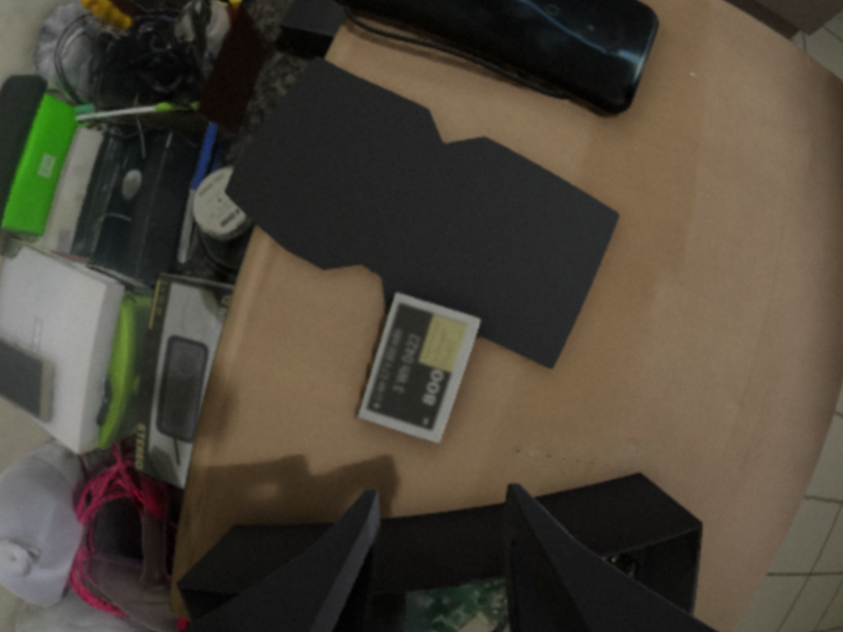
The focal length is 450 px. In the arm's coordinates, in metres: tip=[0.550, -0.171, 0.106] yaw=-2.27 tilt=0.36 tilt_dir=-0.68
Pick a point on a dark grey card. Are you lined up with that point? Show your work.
Dark grey card: pixel (439, 237)
Spot straight below the gripper: (442, 438)
Error right in the image ≈ -0.002 m
Error up in the image ≈ 0.079 m
Image right, in the arm's axes = (cos(yaw), sin(yaw)) = (cos(-2.27), sin(-2.27)) = (-0.644, -0.765)
Image up, in the arm's axes = (-sin(yaw), cos(yaw)) = (0.765, -0.644)
Move = error right · image right + error up · image up = -0.002 · (-0.644, -0.765) + 0.079 · (0.765, -0.644) = (0.062, -0.049) m
New position = tip + move = (0.550, -0.171) + (0.062, -0.049) = (0.612, -0.220) m
Length of the move = √(0.062² + (-0.049)²) = 0.079 m
Lined up (within 0.02 m)? 0.079 ≥ 0.02, so no
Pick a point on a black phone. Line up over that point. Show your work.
Black phone: pixel (590, 38)
Spot straight below the gripper: (442, 438)
Error right in the image ≈ 0.064 m
Error up in the image ≈ 0.171 m
Image right, in the arm's axes = (cos(yaw), sin(yaw)) = (cos(-2.27), sin(-2.27)) = (-0.644, -0.765)
Image up, in the arm's axes = (-sin(yaw), cos(yaw)) = (0.765, -0.644)
Move = error right · image right + error up · image up = 0.064 · (-0.644, -0.765) + 0.171 · (0.765, -0.644) = (0.090, -0.159) m
New position = tip + move = (0.550, -0.171) + (0.090, -0.159) = (0.640, -0.330) m
Length of the move = √(0.090² + (-0.159)²) = 0.183 m
Already lined up (within 0.02 m)? 0.183 ≥ 0.02, so no
